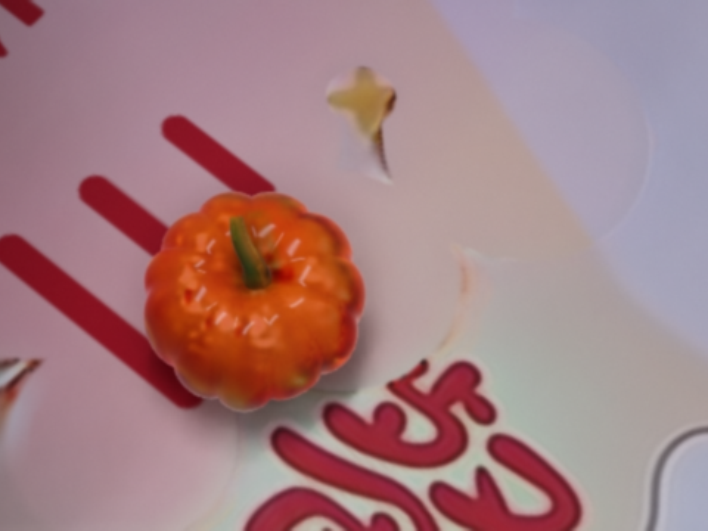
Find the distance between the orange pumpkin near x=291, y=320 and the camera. 67.8cm
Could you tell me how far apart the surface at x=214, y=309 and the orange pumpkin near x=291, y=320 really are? 2.9cm
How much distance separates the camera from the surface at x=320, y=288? 68.6cm
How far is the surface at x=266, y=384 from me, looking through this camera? 68.2cm
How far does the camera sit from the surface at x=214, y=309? 67.7cm
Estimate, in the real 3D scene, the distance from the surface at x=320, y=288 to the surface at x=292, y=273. 1.2cm
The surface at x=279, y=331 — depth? 67.6cm
